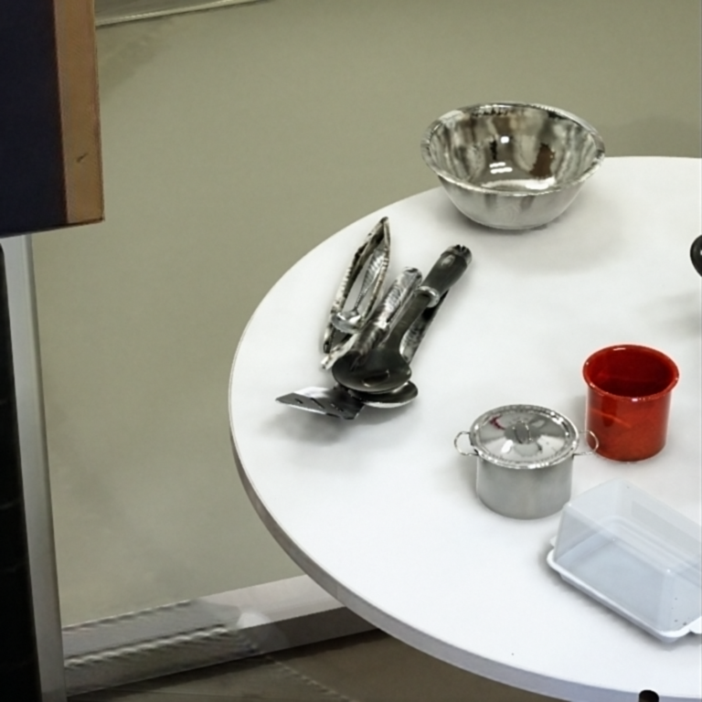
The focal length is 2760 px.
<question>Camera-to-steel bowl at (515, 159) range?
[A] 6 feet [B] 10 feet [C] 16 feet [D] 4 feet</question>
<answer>[B] 10 feet</answer>
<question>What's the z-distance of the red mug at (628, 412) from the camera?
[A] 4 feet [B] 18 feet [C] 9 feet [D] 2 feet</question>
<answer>[C] 9 feet</answer>
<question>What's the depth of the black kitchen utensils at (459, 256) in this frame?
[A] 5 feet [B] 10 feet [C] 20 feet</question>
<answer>[B] 10 feet</answer>
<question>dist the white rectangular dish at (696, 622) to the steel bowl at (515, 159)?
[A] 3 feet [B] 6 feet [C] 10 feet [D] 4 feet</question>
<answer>[A] 3 feet</answer>
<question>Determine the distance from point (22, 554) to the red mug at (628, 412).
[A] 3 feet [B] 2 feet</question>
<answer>[B] 2 feet</answer>
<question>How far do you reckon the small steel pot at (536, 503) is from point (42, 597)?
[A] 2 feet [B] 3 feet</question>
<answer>[B] 3 feet</answer>
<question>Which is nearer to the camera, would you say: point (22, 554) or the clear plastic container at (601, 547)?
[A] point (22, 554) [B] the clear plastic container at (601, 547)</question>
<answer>[B] the clear plastic container at (601, 547)</answer>
